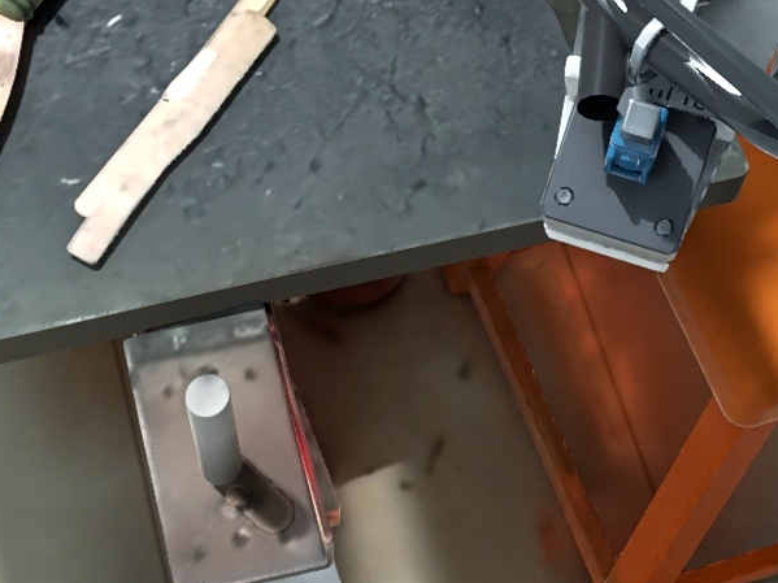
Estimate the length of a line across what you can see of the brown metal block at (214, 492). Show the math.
Actual span ≈ 5.3 cm
Edges: (158, 508), (312, 467)
Apparent span = √((312 − 158)² + (508 − 467)²) = 159 px
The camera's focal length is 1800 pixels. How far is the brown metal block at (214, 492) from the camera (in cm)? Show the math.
Depth = focal length × actual span ÷ apparent span = 1800 × 5.3 ÷ 159 = 60.0 cm
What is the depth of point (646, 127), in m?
0.35
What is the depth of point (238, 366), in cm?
60.8
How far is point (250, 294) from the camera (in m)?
0.61
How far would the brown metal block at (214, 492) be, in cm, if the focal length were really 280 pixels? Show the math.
Depth = focal length × actual span ÷ apparent span = 280 × 5.3 ÷ 159 = 9.3 cm
